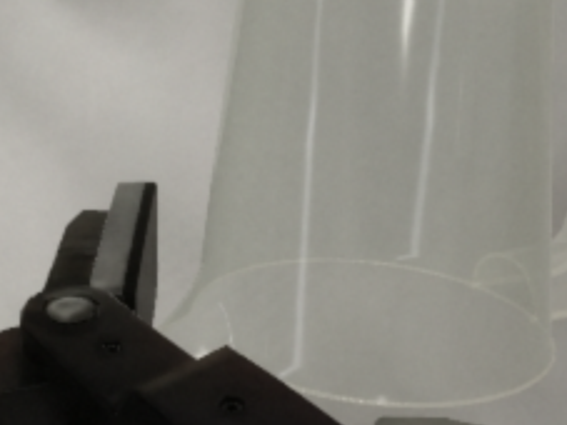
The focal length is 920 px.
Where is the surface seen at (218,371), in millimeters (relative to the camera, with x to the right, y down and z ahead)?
(-7, 16, 95)

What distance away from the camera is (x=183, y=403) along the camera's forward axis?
3.54 inches

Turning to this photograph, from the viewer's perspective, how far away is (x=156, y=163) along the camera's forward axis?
0.244 m

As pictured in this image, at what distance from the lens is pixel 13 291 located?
255mm

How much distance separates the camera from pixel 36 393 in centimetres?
10.7

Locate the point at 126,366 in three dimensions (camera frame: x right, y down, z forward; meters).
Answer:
(-0.017, 0.017, 0.102)

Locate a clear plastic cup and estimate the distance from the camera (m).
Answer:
[340, 141], 0.174 m

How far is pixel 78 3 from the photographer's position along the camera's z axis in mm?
227

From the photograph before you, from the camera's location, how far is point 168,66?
0.235 m

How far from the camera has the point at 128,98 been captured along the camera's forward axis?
23.7 centimetres

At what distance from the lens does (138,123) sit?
24.0cm
